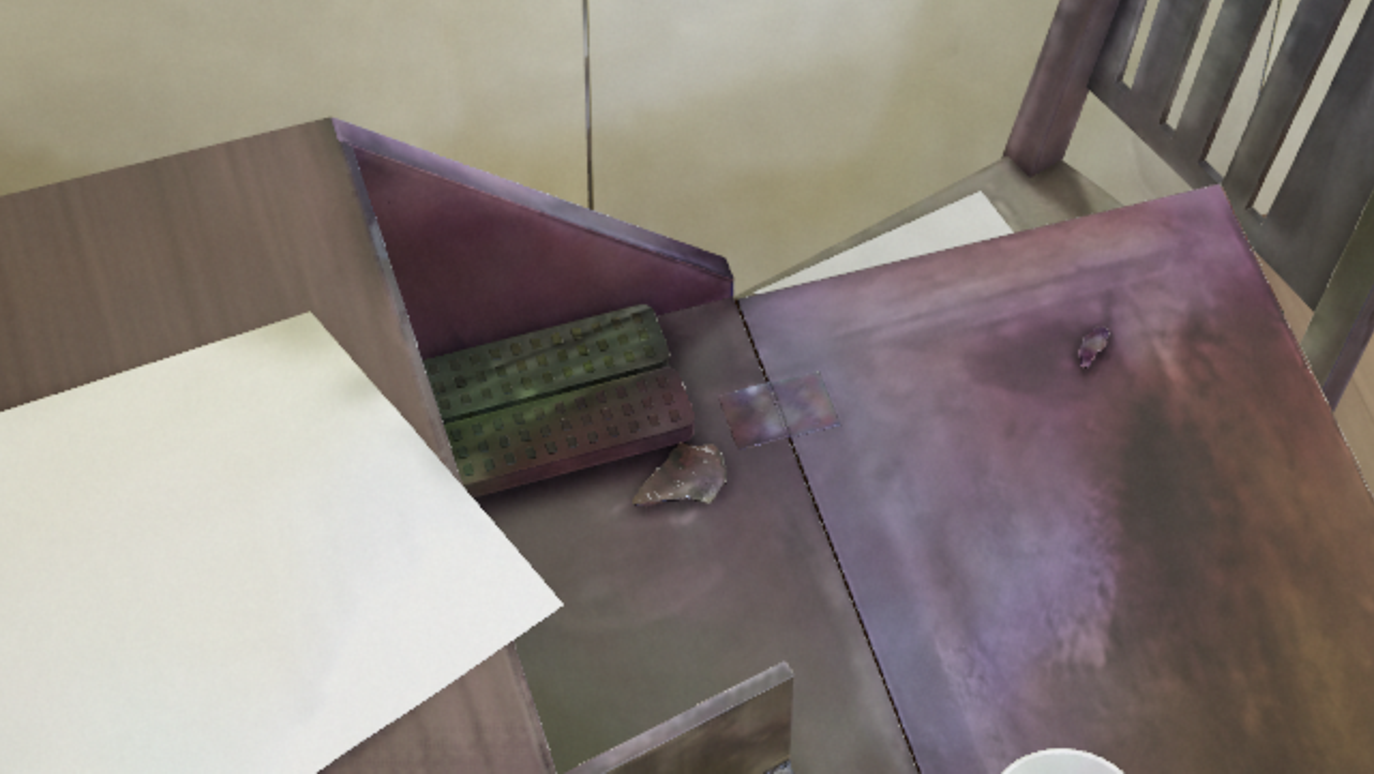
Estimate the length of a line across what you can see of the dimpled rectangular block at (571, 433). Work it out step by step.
Physical size ~ 4.8 cm
Opposite edges: (562, 394), (581, 469)
Size in the image = sqrt((581 - 562)**2 + (469 - 394)**2) = 77 px
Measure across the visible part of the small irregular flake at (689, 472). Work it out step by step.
Physical size ~ 4.5 cm
Opposite edges: (652, 474), (726, 471)
Size in the image = sqrt((726 - 652)**2 + (474 - 471)**2) = 74 px
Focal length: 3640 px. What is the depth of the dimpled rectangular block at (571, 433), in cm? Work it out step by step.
Distance = focal length * physical size / size in the image = 3640 * 4.8 / 77 = 226.9 cm
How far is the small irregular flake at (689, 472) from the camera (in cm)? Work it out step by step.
Distance = focal length * physical size / size in the image = 3640 * 4.5 / 74 = 221.4 cm
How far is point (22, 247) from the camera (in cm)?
198.9
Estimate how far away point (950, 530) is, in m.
2.199
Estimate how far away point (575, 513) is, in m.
2.196
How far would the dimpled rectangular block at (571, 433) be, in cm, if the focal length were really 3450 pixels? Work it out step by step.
Distance = focal length * physical size / size in the image = 3450 * 4.8 / 77 = 215.1 cm
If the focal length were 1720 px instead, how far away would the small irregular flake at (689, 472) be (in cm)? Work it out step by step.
Distance = focal length * physical size / size in the image = 1720 * 4.5 / 74 = 104.6 cm
